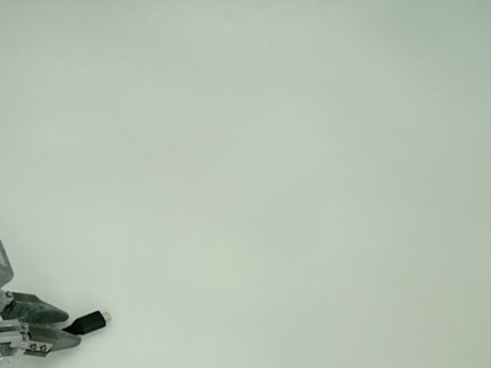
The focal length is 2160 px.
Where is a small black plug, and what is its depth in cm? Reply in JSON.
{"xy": [78, 328], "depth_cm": 172.4}
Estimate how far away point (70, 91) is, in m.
1.903
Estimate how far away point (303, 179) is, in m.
1.855
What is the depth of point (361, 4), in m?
2.000
